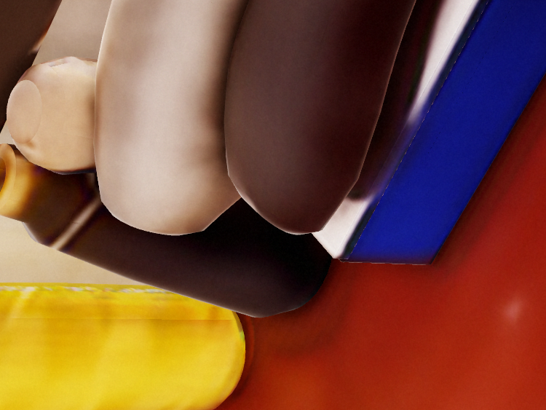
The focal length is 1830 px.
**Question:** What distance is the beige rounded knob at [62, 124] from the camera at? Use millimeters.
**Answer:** 505mm

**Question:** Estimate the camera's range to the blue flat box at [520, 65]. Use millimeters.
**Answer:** 498mm

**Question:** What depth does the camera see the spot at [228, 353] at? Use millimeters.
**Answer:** 589mm

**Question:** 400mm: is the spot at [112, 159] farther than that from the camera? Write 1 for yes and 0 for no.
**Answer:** 1

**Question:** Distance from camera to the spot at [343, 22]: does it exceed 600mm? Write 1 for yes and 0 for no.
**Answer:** 0

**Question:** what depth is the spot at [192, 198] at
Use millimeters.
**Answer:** 502mm

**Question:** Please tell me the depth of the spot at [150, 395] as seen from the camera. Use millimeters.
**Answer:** 574mm

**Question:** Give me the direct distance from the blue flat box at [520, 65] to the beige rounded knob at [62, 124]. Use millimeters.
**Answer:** 127mm

